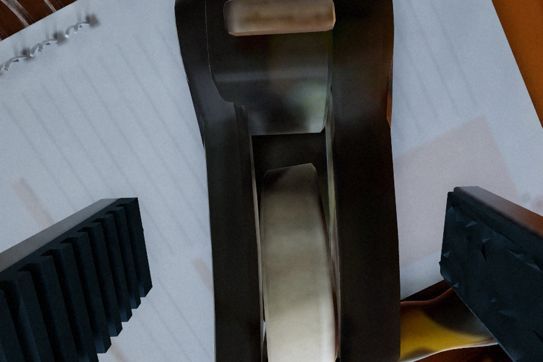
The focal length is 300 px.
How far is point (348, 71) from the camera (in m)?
0.064
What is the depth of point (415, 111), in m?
0.110
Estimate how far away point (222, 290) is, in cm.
7.1
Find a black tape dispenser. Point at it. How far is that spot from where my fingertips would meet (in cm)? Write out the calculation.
Where the fingertips would meet: pixel (292, 239), depth ~ 7.3 cm
Black tape dispenser: pixel (281, 147), depth ~ 10.1 cm
Ahead = object depth - fingertip depth = 10.1 - 7.3 = 2.8 cm
Right of the fingertips ~ -0.4 cm
Down from the fingertips ~ -2.4 cm
Straight-line distance = sqrt(ahead**2 + right**2 + down**2) = sqrt(2.8**2 + (-0.4)**2 + (-2.4)**2) = 3.7 cm
